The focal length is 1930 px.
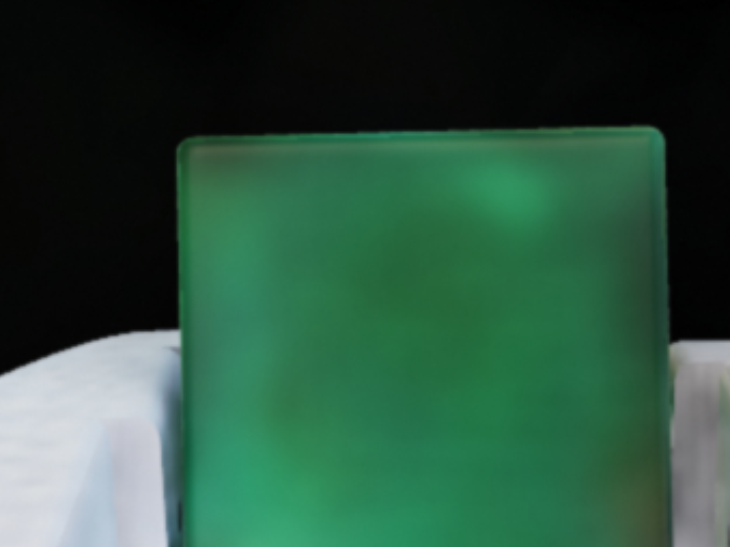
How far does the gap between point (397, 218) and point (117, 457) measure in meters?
0.015

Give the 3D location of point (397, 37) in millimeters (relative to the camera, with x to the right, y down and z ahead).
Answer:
(2, -18, 149)

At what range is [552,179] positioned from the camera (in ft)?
0.258

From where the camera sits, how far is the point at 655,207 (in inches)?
3.07

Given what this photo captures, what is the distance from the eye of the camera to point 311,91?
0.150m

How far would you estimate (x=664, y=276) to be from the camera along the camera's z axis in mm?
78

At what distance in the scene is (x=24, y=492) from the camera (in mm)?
72

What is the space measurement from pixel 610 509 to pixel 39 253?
8.3 centimetres

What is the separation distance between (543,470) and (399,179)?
1.3 centimetres

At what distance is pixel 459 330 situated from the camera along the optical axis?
7.9 centimetres

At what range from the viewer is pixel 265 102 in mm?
150

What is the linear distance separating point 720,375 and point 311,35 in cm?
7.1

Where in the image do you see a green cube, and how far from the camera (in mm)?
(332, 349), 80 mm

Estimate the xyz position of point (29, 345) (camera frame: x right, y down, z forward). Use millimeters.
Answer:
(-26, 6, 153)

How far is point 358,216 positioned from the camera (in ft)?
0.261
